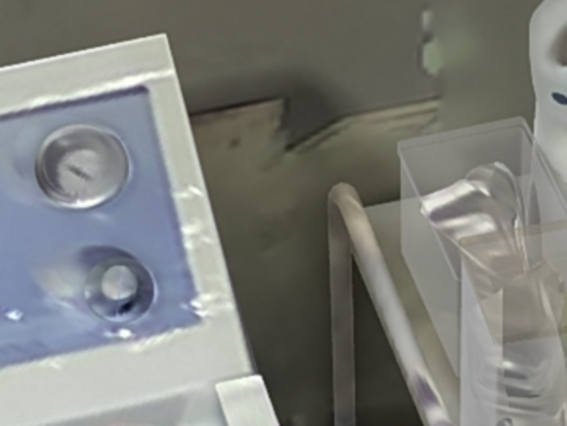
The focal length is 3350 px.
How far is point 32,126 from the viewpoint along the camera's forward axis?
235.1cm

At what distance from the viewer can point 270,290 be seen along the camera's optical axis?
2.749 metres

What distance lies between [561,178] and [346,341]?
27.7cm

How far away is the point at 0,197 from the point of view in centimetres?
232.4

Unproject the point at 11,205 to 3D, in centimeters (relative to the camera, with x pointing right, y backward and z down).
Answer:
(-18.8, -232.2, -0.5)

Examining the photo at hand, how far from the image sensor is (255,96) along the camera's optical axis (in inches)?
102.66

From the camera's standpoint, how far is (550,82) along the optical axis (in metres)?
2.508

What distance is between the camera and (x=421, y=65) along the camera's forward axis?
103.58 inches

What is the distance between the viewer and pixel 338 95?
8.625 feet

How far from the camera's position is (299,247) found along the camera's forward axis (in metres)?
2.726

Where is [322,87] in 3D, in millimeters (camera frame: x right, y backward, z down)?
(31, -2619, -98)

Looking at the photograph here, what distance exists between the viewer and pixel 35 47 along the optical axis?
2.519m

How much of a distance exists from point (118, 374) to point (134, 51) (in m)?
0.252

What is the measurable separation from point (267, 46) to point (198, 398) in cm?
40.4

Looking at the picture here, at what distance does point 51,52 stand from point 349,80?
24.7 cm

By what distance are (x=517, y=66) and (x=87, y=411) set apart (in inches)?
22.41

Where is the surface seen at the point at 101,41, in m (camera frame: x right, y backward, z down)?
(-0.138, -2.532, -0.129)

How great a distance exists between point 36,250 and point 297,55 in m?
0.367
